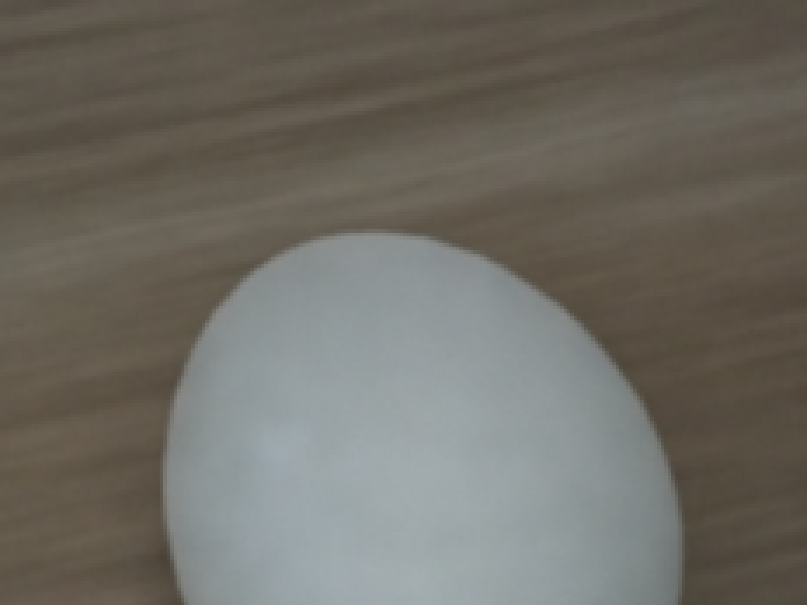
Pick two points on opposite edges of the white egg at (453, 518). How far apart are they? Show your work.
True size ≈ 4.4 cm
Edges: (166, 518), (680, 518)
Size in pixels = 680 - 166 = 514 px
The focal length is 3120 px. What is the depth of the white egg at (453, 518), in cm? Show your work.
Distance from the camera = focal length · true size / size in pixels = 3120 · 4.4 / 514 = 26.7 cm
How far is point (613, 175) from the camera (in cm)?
32.2
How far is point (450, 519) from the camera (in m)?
0.26
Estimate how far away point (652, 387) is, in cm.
31.0
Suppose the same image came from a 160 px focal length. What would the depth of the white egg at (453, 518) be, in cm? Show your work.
Distance from the camera = focal length · true size / size in pixels = 160 · 4.4 / 514 = 1.4 cm
